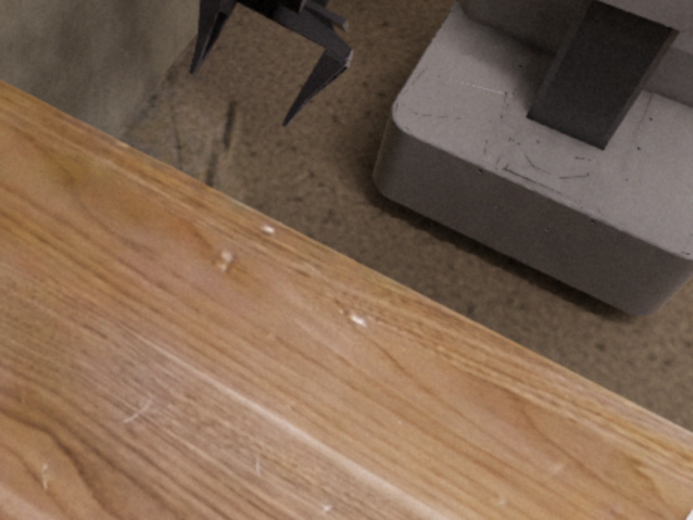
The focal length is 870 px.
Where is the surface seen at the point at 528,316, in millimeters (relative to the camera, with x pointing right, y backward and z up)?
(291, -1529, -87)

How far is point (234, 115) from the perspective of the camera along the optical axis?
164.7 cm

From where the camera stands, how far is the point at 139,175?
54.5cm

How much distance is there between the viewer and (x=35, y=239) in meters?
0.513

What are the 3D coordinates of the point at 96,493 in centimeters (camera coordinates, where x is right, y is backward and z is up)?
(-13.0, -45.1, -12.1)

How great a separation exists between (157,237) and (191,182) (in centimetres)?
4.6

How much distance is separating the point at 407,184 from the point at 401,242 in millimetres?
135

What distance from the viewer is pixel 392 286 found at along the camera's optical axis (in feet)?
1.747

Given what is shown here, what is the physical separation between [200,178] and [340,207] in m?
0.260

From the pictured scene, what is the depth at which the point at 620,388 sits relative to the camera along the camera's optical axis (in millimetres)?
1493

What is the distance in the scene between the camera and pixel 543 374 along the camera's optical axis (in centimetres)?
52.0

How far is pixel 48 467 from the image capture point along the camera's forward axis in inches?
17.84

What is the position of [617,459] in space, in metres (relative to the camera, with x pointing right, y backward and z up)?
(0.138, -0.503, -0.102)

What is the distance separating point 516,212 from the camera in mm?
1400

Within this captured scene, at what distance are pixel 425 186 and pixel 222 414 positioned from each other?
101.0cm

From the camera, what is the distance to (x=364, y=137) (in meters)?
1.661

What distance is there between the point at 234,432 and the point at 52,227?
16.9cm
